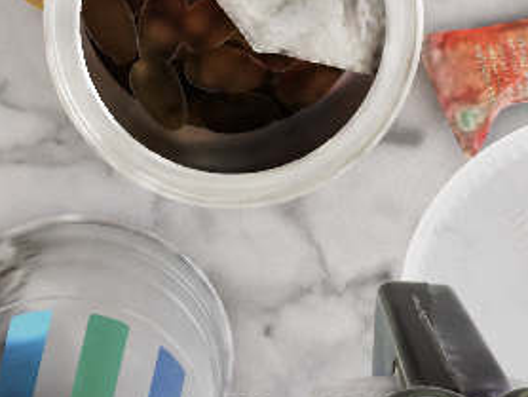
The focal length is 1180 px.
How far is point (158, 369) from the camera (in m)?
0.312
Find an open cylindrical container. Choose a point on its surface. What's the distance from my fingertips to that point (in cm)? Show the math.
Where the fingertips would meet: pixel (408, 343), depth ≈ 17.2 cm
Open cylindrical container: pixel (238, 86), depth ≈ 31.8 cm
Ahead = object depth - fingertip depth = 31.8 - 17.2 = 14.6 cm
Right of the fingertips ≈ -2.1 cm
Down from the fingertips ≈ -6.2 cm
Distance = sqrt(ahead^2 + right^2 + down^2) = sqrt(14.6^2 + (-2.1)^2 + (-6.2)^2) = 16.0 cm
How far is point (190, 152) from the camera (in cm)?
31.6
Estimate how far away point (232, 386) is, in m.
0.379
